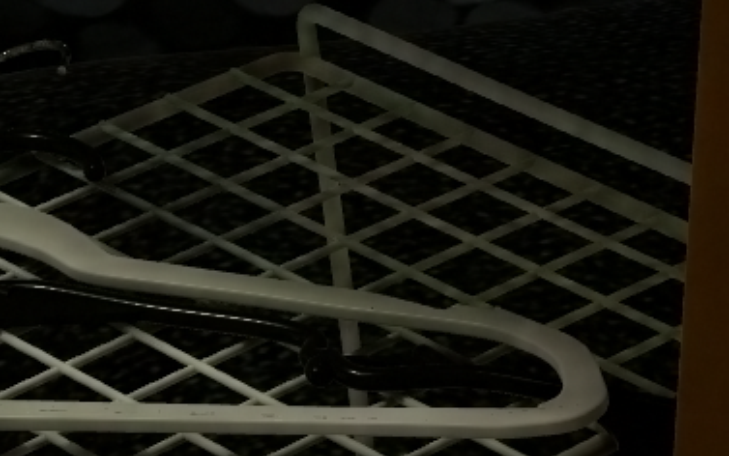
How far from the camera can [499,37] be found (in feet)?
6.729

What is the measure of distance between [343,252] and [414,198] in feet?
1.065

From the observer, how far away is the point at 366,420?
132.2 cm

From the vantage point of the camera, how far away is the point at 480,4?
2328 millimetres

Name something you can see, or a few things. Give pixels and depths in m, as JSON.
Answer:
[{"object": "wire shelf", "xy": [497, 89], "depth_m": 1.511}, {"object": "white clothes hanger", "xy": [89, 261], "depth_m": 1.424}, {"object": "black clothes hanger", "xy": [35, 298], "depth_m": 1.418}]

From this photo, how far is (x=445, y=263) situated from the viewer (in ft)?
6.199

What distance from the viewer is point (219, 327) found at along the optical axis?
1.402m

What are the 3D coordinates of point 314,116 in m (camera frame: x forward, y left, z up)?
(1.584, 0.016, 0.036)

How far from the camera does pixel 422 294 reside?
187.4 cm

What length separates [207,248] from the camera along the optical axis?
1.459 meters

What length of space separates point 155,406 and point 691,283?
0.928 feet

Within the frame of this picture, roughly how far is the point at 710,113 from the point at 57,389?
826 mm

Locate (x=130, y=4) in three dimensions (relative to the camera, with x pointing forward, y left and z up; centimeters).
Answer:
(231.2, 10.9, 10.4)

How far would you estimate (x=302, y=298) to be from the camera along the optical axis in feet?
4.568

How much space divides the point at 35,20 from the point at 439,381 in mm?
947
